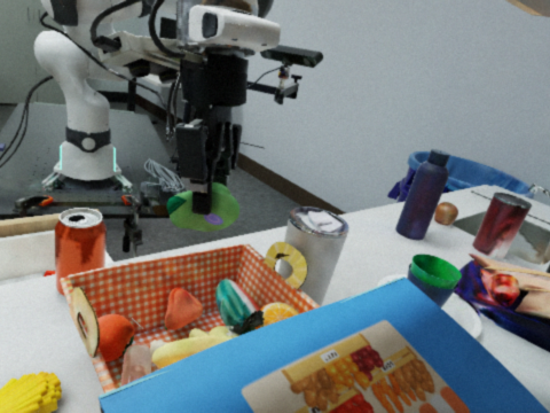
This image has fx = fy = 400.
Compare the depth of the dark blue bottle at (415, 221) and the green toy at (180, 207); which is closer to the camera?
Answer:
The green toy, by the look of it.
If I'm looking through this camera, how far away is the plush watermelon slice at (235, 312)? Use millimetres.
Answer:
It's roughly 529 mm from the lens.
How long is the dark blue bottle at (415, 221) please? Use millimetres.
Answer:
I'd guess 191 mm.
